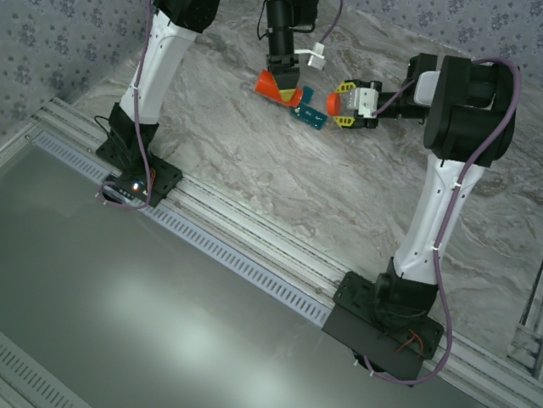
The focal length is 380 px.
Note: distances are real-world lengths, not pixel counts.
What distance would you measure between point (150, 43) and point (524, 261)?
83.3cm

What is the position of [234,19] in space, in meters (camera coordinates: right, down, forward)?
(-0.106, -0.530, 1.079)

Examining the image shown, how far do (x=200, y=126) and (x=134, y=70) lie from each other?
260mm

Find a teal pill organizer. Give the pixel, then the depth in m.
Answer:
[321, 118], 0.892 m

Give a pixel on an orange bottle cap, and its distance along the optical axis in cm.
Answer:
(332, 104), 84.2 cm

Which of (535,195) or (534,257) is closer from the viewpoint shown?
(534,257)

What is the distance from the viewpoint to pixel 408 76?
788 millimetres

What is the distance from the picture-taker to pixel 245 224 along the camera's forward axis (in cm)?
79.4

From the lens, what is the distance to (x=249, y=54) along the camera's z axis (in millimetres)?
1016

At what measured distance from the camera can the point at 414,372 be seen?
26.02 inches

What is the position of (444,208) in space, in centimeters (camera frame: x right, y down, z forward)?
(23.8, 0.6, 51.8)

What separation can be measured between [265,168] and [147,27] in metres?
0.366

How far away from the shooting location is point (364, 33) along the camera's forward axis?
1062 mm

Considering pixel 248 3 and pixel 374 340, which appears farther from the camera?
pixel 248 3

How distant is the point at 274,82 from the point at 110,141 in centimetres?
39.5

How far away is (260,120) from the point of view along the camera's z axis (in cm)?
91.7

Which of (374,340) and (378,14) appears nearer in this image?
(374,340)

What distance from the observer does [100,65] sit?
1012 mm

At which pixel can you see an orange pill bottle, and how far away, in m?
[264, 80], 0.832 m

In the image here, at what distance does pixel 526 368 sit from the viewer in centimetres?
70.3
